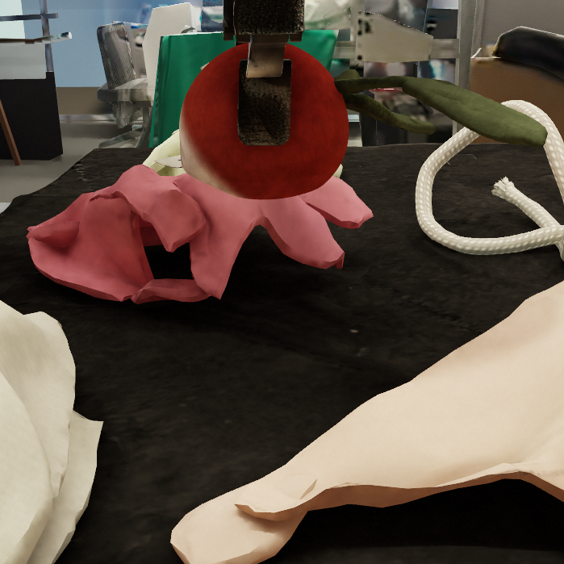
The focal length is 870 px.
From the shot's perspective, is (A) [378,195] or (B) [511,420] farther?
(A) [378,195]

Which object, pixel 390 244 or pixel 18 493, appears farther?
pixel 390 244

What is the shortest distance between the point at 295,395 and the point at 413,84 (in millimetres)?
163

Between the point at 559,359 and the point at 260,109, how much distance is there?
15.9cm

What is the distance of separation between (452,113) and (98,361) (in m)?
0.235

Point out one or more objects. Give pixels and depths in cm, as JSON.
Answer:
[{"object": "pink cloth", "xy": [118, 265], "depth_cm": 55.6}, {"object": "white rope", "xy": [563, 240], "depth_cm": 56.9}, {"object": "red plush turnip", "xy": [326, 98], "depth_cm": 38.3}]

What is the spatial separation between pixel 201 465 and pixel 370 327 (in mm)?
162

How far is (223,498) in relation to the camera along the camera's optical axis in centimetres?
32.9

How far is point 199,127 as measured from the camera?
1.253 feet

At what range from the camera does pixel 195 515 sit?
31.9 cm

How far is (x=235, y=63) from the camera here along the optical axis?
0.380m

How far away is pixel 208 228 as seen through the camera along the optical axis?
1.638ft

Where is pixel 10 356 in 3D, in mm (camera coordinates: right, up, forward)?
(-99, -27, 327)

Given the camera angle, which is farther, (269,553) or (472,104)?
(472,104)

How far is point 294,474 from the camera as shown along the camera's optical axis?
0.338 m

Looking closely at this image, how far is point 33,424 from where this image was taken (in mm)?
315

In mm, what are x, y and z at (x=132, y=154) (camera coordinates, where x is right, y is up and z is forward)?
(-169, 145, 988)

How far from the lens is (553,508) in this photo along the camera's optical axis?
13.34 inches
